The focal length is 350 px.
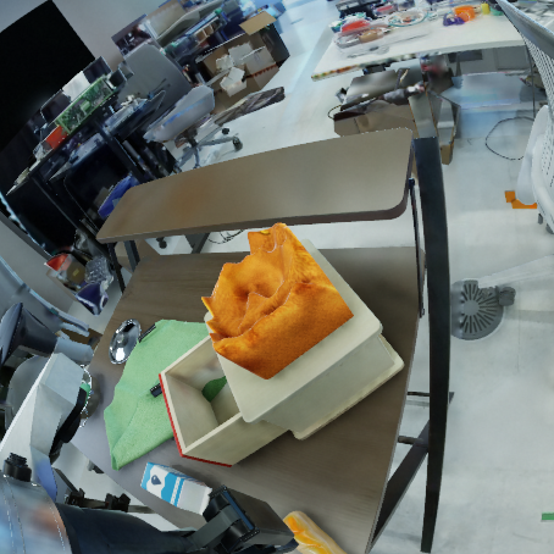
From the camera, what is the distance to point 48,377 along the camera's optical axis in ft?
0.450

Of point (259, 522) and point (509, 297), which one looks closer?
point (259, 522)

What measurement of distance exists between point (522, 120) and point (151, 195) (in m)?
1.712

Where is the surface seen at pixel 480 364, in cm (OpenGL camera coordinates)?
(61.3, -27.5, -91.4)

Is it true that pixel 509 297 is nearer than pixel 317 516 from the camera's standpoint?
No

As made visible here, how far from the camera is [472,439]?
0.810m

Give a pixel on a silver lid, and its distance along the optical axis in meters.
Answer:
(131, 328), 0.647 meters

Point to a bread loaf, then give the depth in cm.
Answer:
[297,522], 29.8 cm

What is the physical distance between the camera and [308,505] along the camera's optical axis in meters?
0.323

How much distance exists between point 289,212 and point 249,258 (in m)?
0.109

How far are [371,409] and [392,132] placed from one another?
0.334 meters

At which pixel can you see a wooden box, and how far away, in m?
(298,400), 0.316 m

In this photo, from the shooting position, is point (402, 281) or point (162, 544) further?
point (402, 281)

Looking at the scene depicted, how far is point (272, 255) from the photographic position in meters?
0.298

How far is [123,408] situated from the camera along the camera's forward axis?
1.769 ft

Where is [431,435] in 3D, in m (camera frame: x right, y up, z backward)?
(0.259, -0.278, -0.517)

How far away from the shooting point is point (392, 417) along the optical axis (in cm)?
33.5

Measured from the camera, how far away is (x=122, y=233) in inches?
23.87

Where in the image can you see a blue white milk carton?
(171, 487)

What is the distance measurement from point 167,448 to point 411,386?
800 mm

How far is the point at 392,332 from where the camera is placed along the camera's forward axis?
390mm
